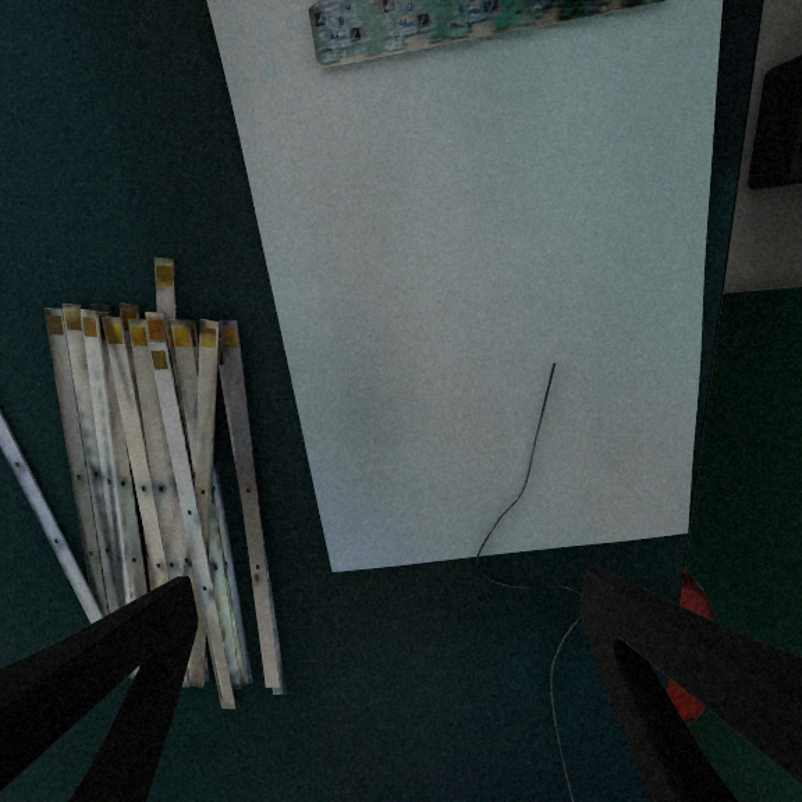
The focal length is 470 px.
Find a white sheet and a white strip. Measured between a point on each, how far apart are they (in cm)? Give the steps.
White sheet: at (468, 155), depth ≈ 20.5 cm
White strip: at (164, 398), depth ≈ 23.4 cm
Difference in the image plane ≈ 18.0 cm
Depth difference = 23.4 − 20.5 = 2.9 cm
Total distance = √(difference in the image plane² + depth difference²) = √(18.0² + 2.9²) = 18.2 cm
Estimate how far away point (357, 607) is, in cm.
28.7
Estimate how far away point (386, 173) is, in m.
0.208
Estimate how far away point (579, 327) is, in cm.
22.7
